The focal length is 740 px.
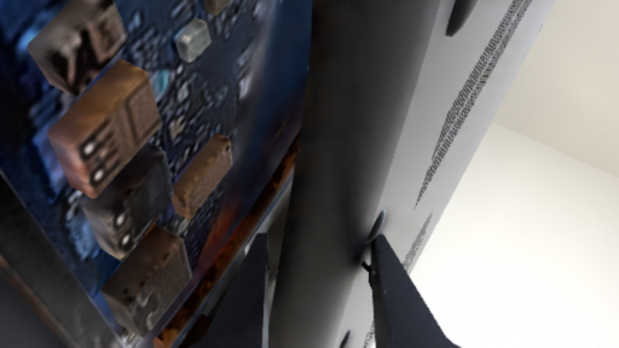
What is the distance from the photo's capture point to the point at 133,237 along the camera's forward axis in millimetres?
122

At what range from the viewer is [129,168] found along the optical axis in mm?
116

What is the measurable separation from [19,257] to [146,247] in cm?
3.2

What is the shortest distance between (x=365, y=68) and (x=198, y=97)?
0.06 meters

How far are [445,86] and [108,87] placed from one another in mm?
49

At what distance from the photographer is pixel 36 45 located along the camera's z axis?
8.5 cm

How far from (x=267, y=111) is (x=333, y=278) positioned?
64 millimetres

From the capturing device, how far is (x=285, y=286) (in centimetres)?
11.0

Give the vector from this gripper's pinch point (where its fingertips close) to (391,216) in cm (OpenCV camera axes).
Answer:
(1.2, -0.3, 0.7)

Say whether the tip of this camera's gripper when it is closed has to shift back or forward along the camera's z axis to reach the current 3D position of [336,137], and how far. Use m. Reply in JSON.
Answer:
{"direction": "back", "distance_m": 0.036}

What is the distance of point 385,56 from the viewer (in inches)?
2.95

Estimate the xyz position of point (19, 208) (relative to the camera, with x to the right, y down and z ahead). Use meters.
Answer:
(-0.039, 0.005, 0.100)

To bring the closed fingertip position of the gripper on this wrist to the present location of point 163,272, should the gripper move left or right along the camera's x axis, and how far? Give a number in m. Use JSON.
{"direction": "left", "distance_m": 0.029}

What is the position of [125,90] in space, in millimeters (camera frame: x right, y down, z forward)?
(-25, -11, 100)

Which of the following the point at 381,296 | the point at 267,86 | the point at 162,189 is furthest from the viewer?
the point at 267,86

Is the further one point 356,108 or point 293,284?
point 293,284

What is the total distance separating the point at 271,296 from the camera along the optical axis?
0.21 m

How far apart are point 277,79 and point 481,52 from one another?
45 mm

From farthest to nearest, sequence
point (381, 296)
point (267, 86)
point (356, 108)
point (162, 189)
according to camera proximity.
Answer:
point (267, 86) > point (162, 189) > point (381, 296) > point (356, 108)

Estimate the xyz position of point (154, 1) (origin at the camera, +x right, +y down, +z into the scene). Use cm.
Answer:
(-2.2, -2.4, 10.5)

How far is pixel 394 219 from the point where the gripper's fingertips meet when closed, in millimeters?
20

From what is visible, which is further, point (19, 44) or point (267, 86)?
point (267, 86)

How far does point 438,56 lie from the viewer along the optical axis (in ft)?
0.30

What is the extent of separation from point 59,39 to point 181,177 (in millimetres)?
57

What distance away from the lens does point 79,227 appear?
0.11 m

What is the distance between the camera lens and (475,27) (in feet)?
0.37

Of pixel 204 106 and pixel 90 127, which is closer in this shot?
pixel 90 127
